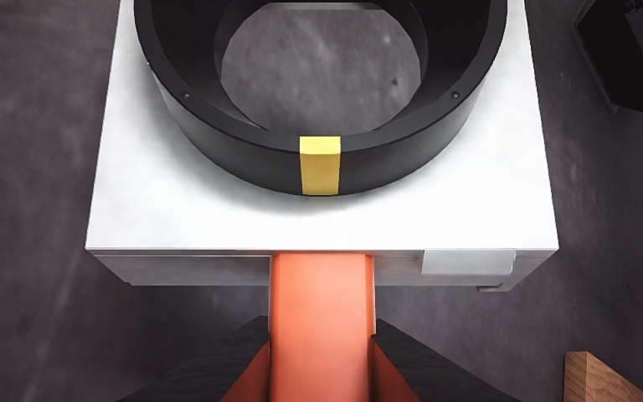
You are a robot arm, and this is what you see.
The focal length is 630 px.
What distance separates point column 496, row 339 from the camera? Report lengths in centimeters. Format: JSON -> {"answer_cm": 29.3}
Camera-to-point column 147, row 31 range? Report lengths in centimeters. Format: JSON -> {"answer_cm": 10.2}
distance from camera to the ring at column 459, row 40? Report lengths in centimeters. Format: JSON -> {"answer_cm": 11.0}
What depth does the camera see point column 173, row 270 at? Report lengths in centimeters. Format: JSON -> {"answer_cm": 11.9}
